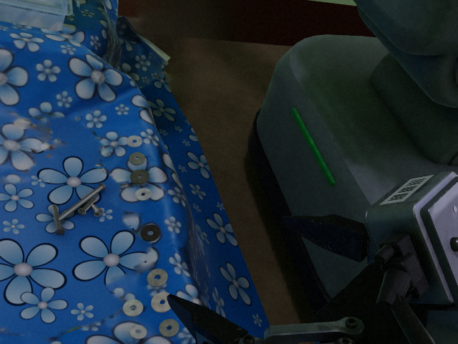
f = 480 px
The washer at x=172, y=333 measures 1.6 cm across.
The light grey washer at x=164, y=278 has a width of 1.8 cm.
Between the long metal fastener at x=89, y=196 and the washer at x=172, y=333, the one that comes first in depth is the washer.
